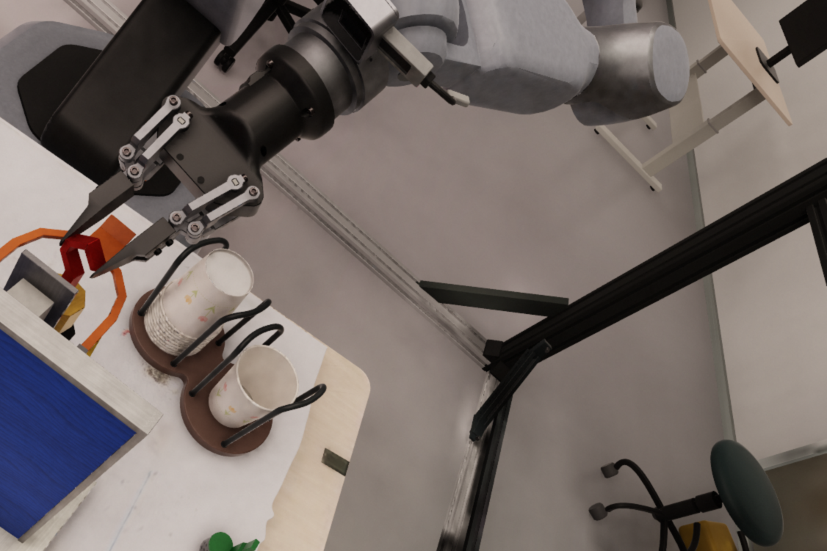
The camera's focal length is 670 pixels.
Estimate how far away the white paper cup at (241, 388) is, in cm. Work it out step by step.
Actual size ≈ 9.9 cm
Opposite edges: (208, 404), (292, 364)
Size in the image = sqrt((292 - 208)^2 + (404 - 364)^2) = 93 px
Distance from the camera = focal length * actual size / size in the image = 670 * 9.9 / 93 = 71.3 cm
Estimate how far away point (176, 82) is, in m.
1.163
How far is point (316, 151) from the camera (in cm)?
209.7
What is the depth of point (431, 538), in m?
1.705
